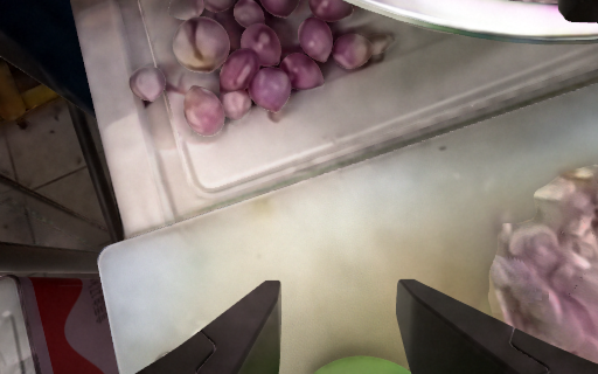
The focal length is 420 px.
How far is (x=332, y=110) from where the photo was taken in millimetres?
262

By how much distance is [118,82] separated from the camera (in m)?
0.277

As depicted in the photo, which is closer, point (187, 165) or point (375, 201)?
point (375, 201)

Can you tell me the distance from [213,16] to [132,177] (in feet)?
0.395

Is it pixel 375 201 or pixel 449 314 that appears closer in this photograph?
pixel 449 314

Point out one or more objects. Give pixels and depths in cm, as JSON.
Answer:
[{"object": "whole shallot", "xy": [195, 52], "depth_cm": 24.8}, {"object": "pink shallot", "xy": [200, 120], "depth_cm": 24.4}]

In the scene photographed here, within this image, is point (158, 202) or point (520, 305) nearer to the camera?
point (520, 305)

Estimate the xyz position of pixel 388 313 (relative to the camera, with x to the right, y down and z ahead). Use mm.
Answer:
(47, 67, 220)

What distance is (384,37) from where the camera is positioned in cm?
26.2

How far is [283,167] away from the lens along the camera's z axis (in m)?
0.257

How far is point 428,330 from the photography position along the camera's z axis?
0.085 m

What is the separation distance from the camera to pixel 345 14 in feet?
0.867

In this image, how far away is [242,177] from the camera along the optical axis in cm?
25.7

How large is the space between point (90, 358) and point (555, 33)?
2.320ft

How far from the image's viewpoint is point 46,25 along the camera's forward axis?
0.549 m

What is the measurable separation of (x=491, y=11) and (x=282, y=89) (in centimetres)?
13.6

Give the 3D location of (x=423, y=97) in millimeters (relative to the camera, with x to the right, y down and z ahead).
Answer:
(77, -56, 260)

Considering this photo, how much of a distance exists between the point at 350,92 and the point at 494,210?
0.110m
